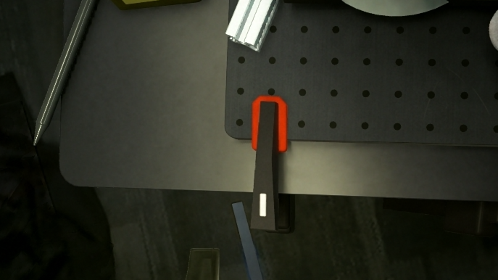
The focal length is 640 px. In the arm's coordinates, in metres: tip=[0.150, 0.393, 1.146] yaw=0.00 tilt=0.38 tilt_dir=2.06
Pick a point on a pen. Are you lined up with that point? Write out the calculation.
Pen: at (87, 12)
Spot straight below the gripper: (360, 208)
Offset right in the image: about -0.232 m
Offset up in the image: about 0.176 m
Image right, in the arm's axes = (cos(yaw), sin(yaw)) = (cos(0.00), sin(0.00)) = (1.000, 0.000)
Image up, in the arm's axes = (-sin(yaw), cos(yaw)) = (0.000, 1.000)
Move = offset right * image right + offset up * image up = -0.232 * (1.000, 0.000) + 0.176 * (0.000, 1.000) = (-0.232, 0.176) m
Goal = tip + move = (0.150, 0.393) + (-0.232, 0.176) = (-0.082, 0.569) m
Length of the move = sqrt((-0.232)^2 + 0.176^2) = 0.291 m
Lined up (within 0.02 m)? 0.291 >= 0.02, so no
